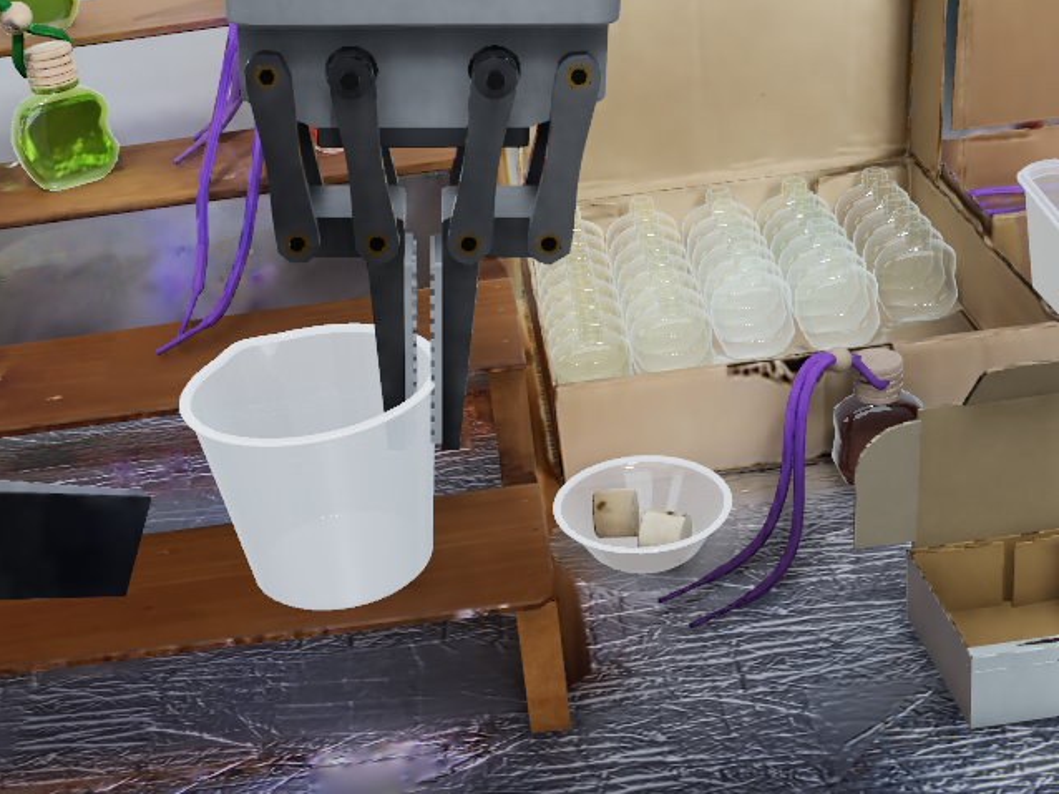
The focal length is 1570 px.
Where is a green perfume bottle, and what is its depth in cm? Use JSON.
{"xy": [77, 140], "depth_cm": 62.0}
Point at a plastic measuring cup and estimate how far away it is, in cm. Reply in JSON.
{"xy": [297, 441], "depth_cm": 39.7}
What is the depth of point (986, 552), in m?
0.548
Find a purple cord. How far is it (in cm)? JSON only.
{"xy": [794, 404], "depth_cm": 60.6}
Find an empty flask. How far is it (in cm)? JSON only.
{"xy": [736, 304], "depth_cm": 73.4}
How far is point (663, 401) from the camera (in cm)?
64.9
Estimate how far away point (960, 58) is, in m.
0.795
